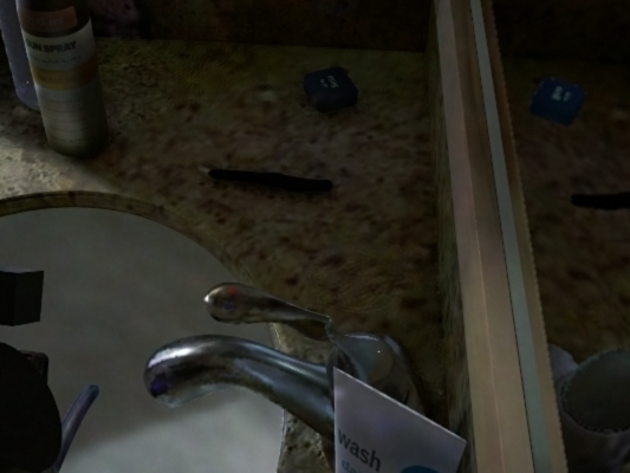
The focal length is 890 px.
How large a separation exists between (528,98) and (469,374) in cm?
15.3

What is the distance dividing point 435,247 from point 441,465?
0.343m

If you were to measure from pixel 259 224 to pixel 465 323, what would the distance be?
0.228 m

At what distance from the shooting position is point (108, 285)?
0.765m

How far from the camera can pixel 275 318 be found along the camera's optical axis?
47.6 cm

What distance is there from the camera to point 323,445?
554 mm

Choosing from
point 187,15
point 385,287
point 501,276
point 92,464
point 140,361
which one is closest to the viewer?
point 501,276

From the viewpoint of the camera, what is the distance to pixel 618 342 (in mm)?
294

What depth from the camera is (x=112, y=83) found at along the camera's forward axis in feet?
2.702

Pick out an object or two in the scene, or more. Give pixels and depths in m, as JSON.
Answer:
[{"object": "slim black rod", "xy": [242, 176], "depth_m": 0.723}, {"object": "sun spray", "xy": [53, 27], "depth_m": 0.655}, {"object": "faucet", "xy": [207, 370], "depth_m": 0.501}]

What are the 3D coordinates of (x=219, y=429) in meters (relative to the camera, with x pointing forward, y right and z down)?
(0.735, -0.079, 0.159)

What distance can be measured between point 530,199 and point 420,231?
0.261 metres

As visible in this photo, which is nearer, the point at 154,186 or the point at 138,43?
the point at 154,186

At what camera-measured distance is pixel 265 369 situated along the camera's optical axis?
1.660ft

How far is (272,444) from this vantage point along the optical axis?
0.725 m

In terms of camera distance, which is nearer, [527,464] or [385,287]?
[527,464]

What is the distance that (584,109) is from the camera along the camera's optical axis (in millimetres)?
351

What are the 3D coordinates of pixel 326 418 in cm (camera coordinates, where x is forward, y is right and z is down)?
(51.7, 0.7, 10.5)
